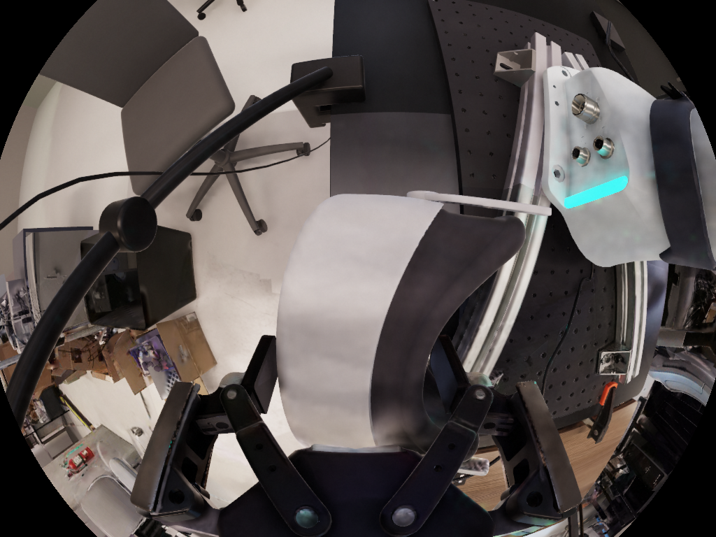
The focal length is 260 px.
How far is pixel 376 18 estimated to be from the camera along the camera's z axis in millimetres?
230

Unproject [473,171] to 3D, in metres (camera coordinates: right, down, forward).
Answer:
(0.118, -0.099, 0.233)

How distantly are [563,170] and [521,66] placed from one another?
0.16 metres

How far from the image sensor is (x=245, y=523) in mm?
42

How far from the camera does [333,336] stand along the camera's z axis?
105 mm

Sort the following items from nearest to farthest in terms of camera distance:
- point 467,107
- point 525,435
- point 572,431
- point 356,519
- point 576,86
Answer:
point 356,519
point 525,435
point 576,86
point 467,107
point 572,431

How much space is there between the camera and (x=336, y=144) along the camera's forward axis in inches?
10.01

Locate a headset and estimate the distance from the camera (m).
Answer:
(373, 323), 0.101 m

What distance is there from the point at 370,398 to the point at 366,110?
0.895ft

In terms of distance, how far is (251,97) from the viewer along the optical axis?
0.86 meters

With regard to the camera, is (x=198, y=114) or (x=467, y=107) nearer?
(x=467, y=107)

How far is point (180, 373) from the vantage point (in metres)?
0.83

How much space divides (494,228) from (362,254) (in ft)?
0.21

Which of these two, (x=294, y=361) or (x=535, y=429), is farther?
(x=294, y=361)

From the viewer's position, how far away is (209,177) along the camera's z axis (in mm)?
859

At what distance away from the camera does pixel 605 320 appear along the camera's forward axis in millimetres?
231

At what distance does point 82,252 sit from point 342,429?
1494 millimetres

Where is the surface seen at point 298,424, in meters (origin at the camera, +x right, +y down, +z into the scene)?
(-0.031, 0.081, 0.115)
